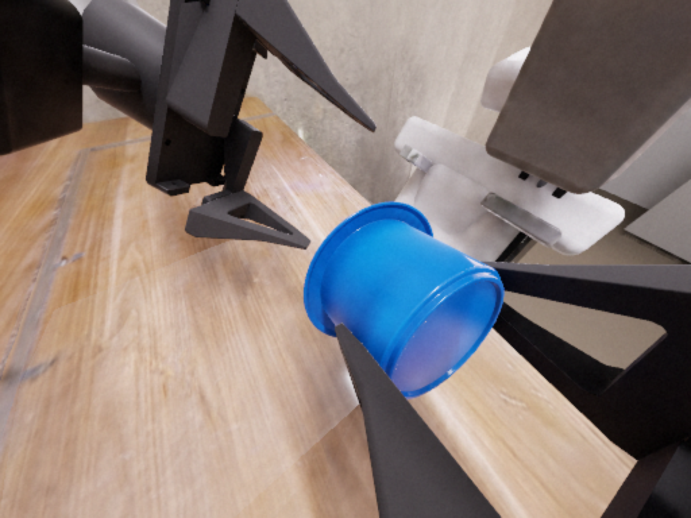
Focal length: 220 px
In camera coordinates, the spot at pixel x=605, y=119 has a depth of 24.7 centimetres.
The spot at pixel x=136, y=180 and the spot at pixel x=408, y=95 are 119.1 centimetres apart.
The spot at pixel x=254, y=70 appears at a camera distance of 75.8 centimetres.
Along the camera's viewing axis, the blue container at x=424, y=331 is 6.6 centimetres out.
The real-world distance between the spot at pixel x=605, y=119 and the spot at pixel x=3, y=309 is approximately 74.8 centimetres.
